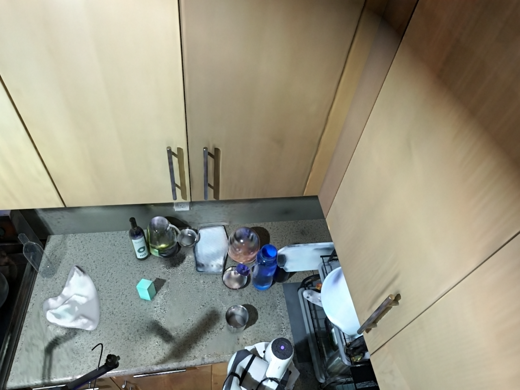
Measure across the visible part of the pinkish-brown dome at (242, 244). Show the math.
Actual size ≈ 14.7 cm
Edge pixels: (227, 242), (259, 248)
Size in the image = sqrt((259 - 227)^2 + (248 - 242)^2) = 33 px
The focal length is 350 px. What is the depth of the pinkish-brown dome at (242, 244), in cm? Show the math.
Distance = focal length * actual size / size in the image = 350 * 14.7 / 33 = 155.9 cm
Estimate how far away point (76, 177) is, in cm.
95.3
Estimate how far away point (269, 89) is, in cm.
82.8
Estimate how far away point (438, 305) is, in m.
0.60
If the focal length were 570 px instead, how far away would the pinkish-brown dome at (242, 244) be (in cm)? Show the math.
Distance = focal length * actual size / size in the image = 570 * 14.7 / 33 = 253.9 cm
